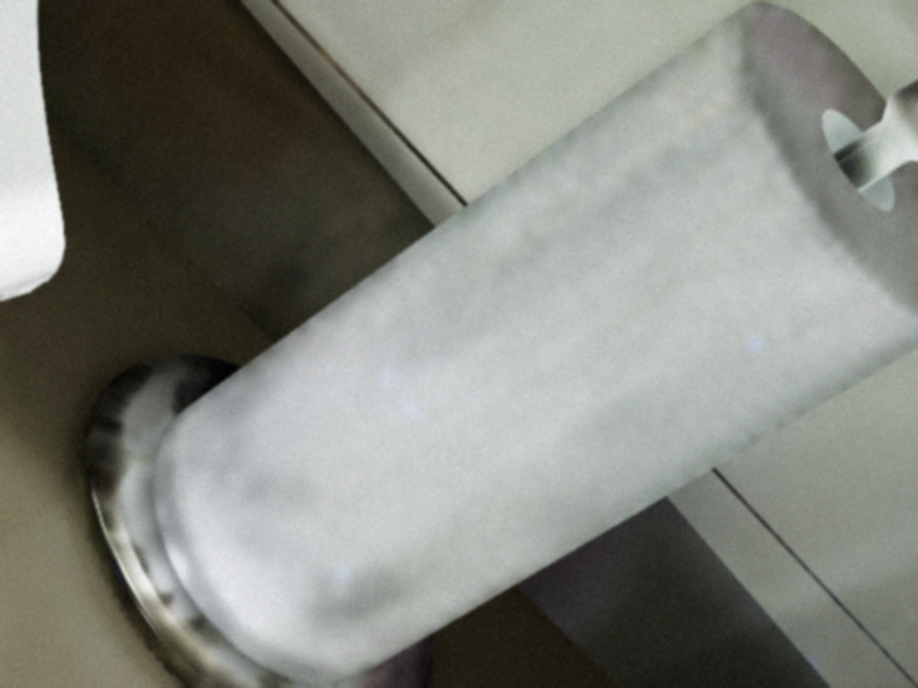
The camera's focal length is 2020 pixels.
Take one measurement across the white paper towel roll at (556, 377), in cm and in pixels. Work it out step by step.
Actual size ≈ 12.5 cm
Opposite edges: (452, 216), (642, 510)
Apparent size = √((642 - 452)² + (510 - 216)²) = 350 px
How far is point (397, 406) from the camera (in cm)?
71.0
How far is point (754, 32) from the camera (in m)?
0.669
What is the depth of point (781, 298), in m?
0.644
